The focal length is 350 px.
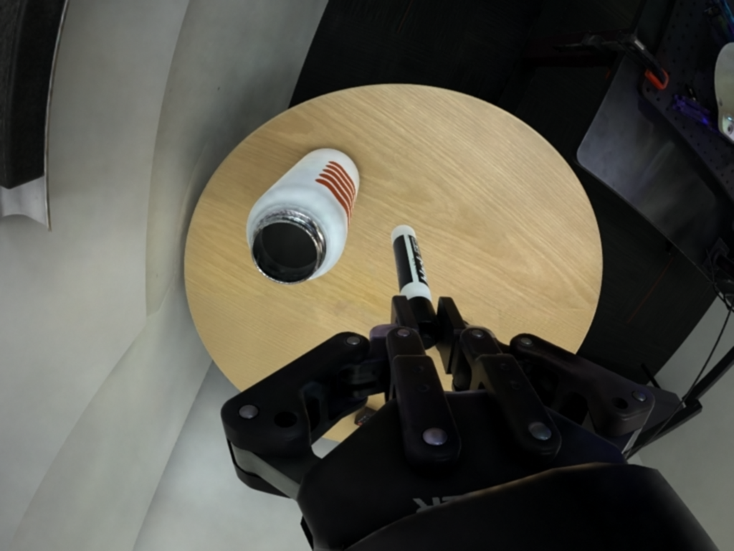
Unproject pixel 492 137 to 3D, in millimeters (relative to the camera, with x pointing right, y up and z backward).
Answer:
(170, 186, -428)

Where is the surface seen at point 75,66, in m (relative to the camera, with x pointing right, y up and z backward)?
(-0.209, 0.150, -0.157)

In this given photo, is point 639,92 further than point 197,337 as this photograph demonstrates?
No

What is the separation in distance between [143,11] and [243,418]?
1.063 feet

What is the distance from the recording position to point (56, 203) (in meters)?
0.20

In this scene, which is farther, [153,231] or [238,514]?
[238,514]

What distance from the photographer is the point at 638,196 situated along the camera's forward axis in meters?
0.44

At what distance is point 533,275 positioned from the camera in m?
0.53

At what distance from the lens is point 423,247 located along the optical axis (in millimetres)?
516

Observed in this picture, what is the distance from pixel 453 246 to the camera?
512 mm

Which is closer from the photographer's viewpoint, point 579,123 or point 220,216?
point 220,216

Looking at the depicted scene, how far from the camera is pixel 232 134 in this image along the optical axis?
2.096ft

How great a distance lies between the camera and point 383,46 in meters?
0.93

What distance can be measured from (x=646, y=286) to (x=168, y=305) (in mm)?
1867

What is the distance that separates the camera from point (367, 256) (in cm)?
52.7

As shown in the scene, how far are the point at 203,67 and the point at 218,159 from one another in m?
0.24

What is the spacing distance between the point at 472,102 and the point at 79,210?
1.508 feet
